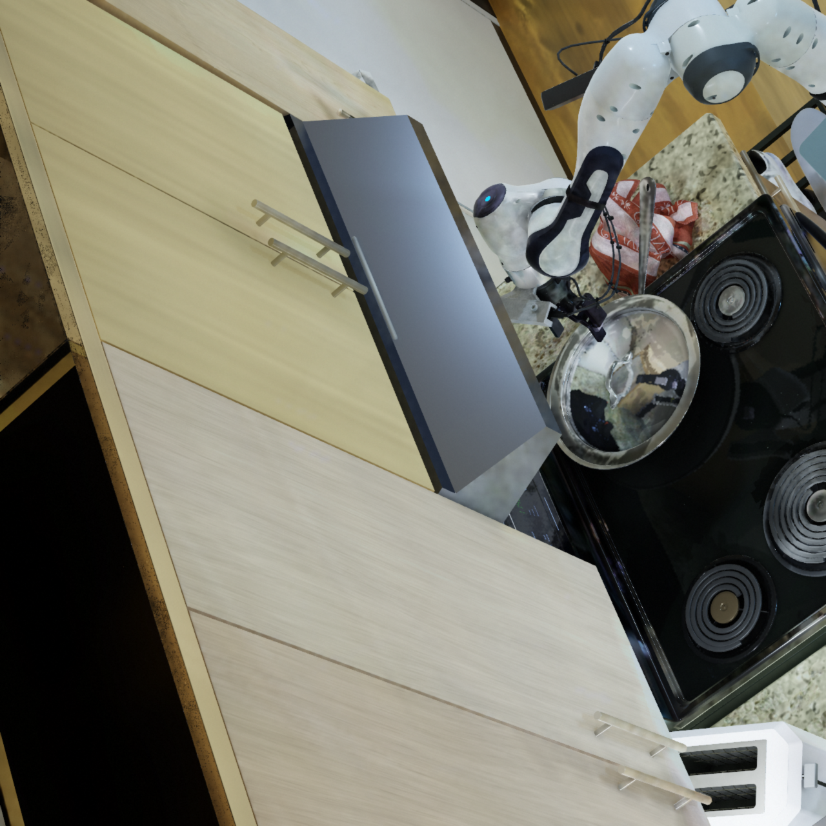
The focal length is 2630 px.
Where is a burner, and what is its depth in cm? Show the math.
Position in the image: (735, 298)
Endpoints: (700, 329), (761, 269)
Size in pixels = √((761 - 700)² + (329 - 269)²) = 86 px
Actual size ≈ 14.8 cm
Depth = focal length · actual size / size in pixels = 2630 · 14.8 / 86 = 452.6 cm
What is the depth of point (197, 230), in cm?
356.7
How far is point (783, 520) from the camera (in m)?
4.336
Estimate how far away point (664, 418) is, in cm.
450.5
